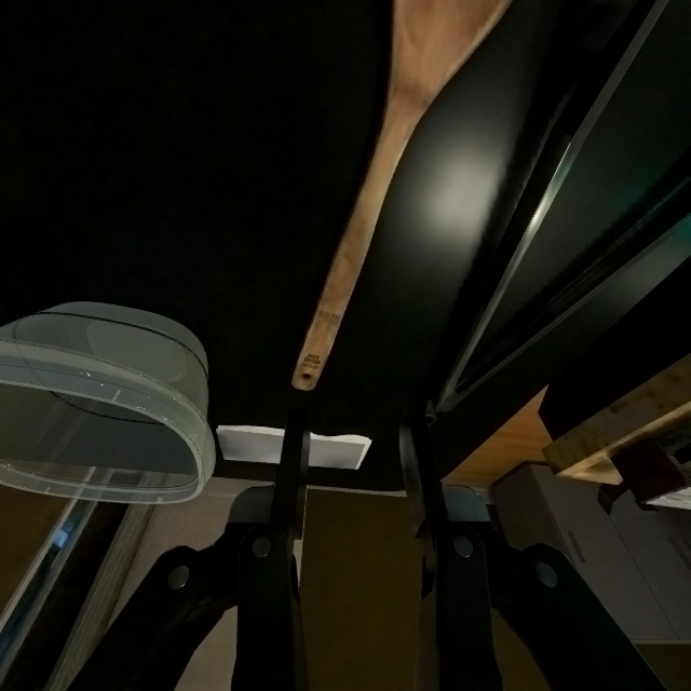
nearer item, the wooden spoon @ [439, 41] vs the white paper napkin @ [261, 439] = the wooden spoon
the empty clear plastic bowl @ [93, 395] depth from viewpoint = 14.1 cm
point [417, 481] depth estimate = 9.2 cm
